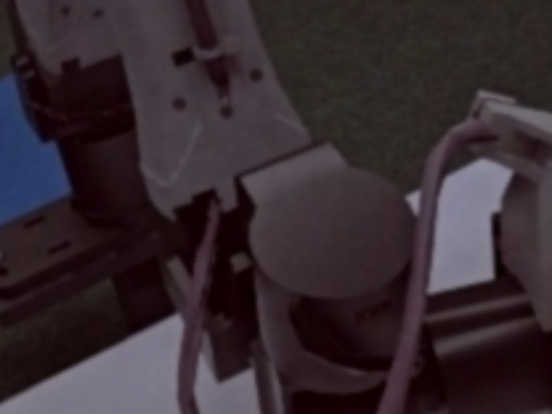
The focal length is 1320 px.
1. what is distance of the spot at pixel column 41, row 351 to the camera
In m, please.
1.825m
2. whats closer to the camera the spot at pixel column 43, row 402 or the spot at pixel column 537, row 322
the spot at pixel column 537, row 322
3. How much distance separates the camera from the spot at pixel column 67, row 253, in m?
0.789m
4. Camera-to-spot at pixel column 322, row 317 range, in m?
0.432m
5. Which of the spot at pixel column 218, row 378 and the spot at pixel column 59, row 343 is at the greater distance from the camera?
the spot at pixel column 59, row 343
